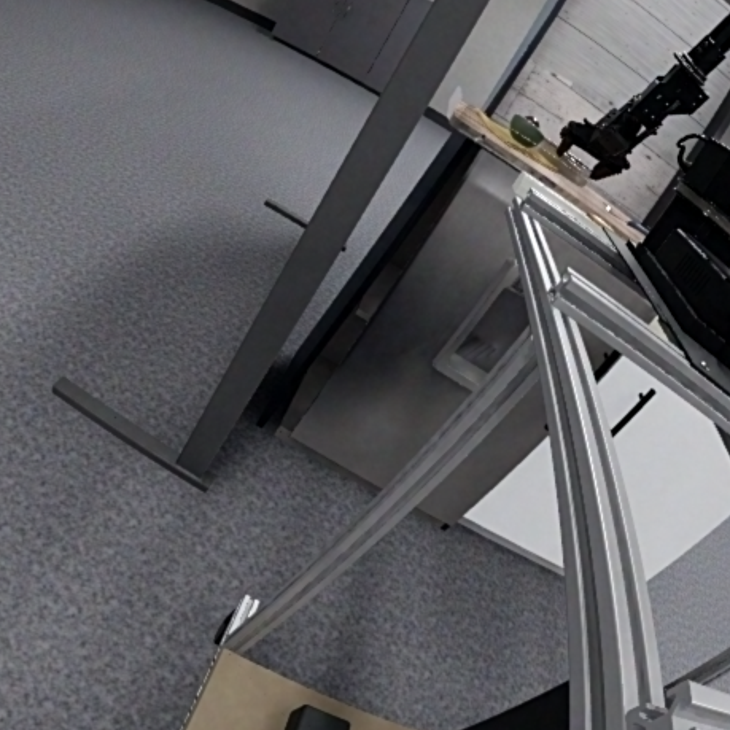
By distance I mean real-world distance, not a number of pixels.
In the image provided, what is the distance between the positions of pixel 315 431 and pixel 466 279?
1.180ft

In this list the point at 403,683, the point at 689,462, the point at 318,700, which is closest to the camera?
the point at 318,700

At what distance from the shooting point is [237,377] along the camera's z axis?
693 millimetres

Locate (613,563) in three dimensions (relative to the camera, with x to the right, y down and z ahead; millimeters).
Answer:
(79, 64, 165)

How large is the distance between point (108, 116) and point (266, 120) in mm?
881

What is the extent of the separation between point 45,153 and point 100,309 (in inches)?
23.20

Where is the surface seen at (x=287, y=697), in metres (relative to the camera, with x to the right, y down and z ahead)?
(-0.073, 0.371, 0.561)

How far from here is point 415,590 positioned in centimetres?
88.9

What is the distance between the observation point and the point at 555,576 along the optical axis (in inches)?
43.06

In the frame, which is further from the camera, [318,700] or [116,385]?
[116,385]

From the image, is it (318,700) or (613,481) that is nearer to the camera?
(613,481)

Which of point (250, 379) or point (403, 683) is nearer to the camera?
point (250, 379)

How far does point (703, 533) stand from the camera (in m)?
0.98

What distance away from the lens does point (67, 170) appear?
3.949ft

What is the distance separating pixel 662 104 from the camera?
1.728ft

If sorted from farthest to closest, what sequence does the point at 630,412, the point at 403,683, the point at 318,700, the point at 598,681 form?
1. the point at 630,412
2. the point at 403,683
3. the point at 318,700
4. the point at 598,681

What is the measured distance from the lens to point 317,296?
55.01 inches

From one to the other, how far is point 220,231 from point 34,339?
2.174 feet

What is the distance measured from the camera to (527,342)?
325mm

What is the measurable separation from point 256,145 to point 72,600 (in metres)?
1.78

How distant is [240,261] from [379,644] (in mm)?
917

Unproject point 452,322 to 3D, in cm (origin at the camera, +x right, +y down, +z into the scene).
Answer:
(12.2, -5.8, 79.5)

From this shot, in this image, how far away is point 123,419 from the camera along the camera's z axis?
31.37 inches
